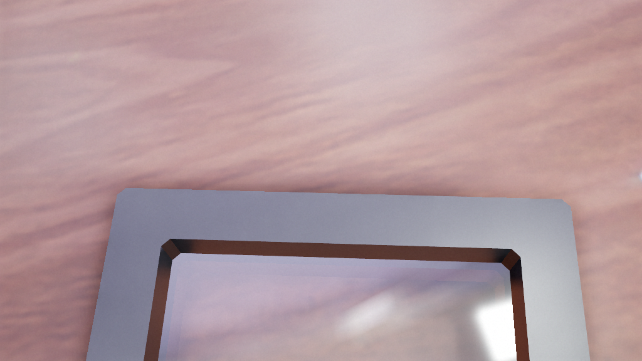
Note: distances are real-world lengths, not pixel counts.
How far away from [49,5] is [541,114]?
11.1cm

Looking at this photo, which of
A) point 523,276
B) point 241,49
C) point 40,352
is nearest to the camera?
point 523,276

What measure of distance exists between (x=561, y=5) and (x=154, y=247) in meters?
0.103

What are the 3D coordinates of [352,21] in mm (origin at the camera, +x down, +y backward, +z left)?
(-35, -142, -7)

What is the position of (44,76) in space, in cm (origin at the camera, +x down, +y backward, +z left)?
(-2.2, -13.8, 5.9)

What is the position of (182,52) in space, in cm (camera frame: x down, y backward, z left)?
(-2.8, -14.0, 3.0)

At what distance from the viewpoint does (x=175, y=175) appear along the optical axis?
0.418 ft

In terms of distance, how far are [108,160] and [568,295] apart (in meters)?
0.089

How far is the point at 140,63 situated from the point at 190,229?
0.187ft

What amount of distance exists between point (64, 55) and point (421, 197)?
0.088 metres

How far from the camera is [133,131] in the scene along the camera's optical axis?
0.132 meters

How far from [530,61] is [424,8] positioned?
0.026 meters

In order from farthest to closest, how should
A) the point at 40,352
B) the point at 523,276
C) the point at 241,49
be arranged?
the point at 241,49
the point at 40,352
the point at 523,276

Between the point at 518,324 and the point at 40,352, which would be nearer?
the point at 518,324

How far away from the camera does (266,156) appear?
0.129 metres

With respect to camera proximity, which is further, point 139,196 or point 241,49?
point 241,49

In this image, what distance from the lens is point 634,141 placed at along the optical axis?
128 mm

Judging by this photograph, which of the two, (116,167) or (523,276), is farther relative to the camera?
(116,167)

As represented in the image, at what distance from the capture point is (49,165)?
0.129 m

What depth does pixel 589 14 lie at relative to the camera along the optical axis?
0.141 metres

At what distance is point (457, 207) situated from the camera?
0.096 meters

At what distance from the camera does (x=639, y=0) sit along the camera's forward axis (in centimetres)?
14.3

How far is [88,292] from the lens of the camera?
118mm
